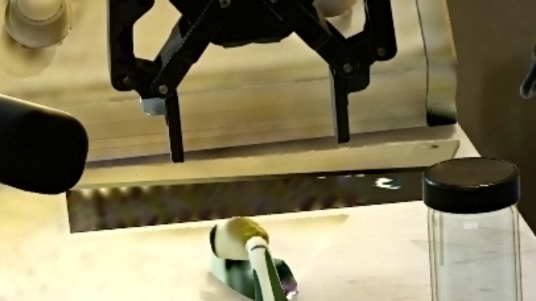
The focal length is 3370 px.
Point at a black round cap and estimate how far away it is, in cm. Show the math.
Pixel: (454, 192)
Edge pixels: (422, 185), (519, 185)
Size in pixels = 519 − 422 = 97 px
Real size ≈ 5.0 cm
Distance from the camera = focal length × real size ÷ size in pixels = 3370 × 5.0 ÷ 97 = 173.7 cm
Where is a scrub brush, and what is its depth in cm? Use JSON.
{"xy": [234, 267], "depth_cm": 189.9}
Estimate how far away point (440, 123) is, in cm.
215.1
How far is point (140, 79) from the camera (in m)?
1.735
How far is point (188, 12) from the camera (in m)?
1.718
